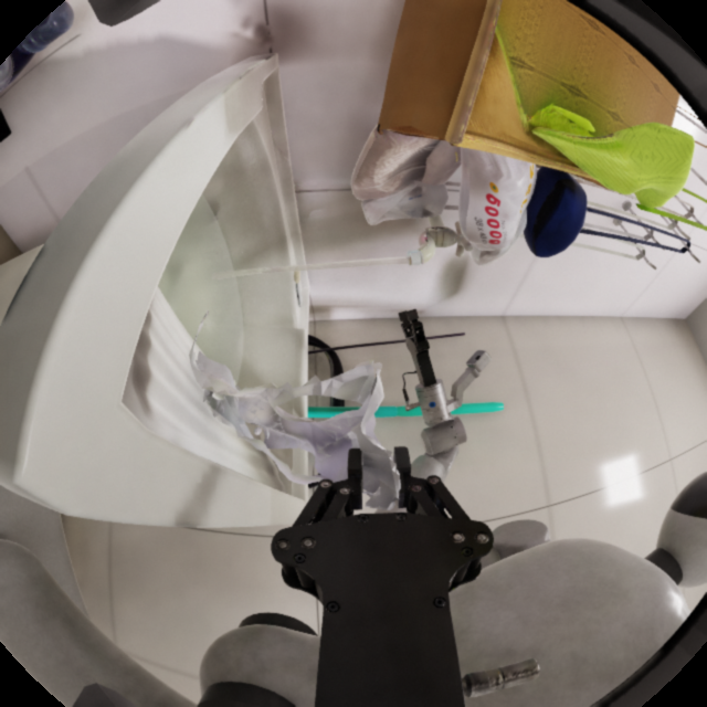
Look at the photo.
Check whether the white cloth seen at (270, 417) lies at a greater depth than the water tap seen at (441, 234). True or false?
False
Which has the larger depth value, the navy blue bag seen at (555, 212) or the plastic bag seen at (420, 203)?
plastic bag
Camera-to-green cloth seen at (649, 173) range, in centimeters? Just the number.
14.3
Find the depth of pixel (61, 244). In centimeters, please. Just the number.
8.0
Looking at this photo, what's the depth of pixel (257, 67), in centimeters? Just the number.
23.1
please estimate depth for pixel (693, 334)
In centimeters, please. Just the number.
90.0
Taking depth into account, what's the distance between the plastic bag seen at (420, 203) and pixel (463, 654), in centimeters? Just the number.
56.2
